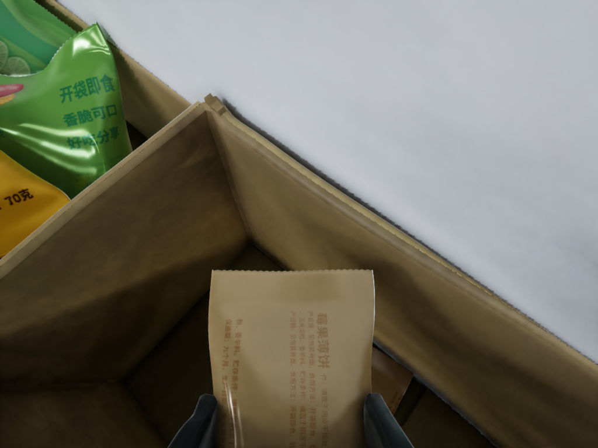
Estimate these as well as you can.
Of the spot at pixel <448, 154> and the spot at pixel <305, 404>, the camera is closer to the spot at pixel <448, 154>.
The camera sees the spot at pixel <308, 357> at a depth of 11.9 cm.
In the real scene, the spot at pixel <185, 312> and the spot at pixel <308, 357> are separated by 21.0 cm, point to point.
